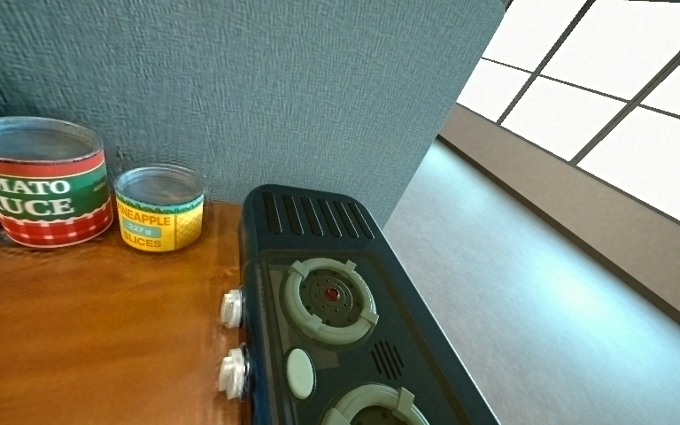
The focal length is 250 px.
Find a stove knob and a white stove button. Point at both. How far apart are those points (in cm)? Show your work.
Stove knob: at (227, 379), depth ≈ 16.3 cm
White stove button: at (297, 360), depth ≈ 16.6 cm
Gap across the image ≈ 4.6 cm
Depth gap = 16.6 - 16.3 = 0.3 cm
Total distance = √(gap across the image² + depth gap²) = √(4.6² + 0.3²) = 4.6 cm
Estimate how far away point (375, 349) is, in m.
0.199
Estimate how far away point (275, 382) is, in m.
0.153
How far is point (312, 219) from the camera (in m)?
0.291
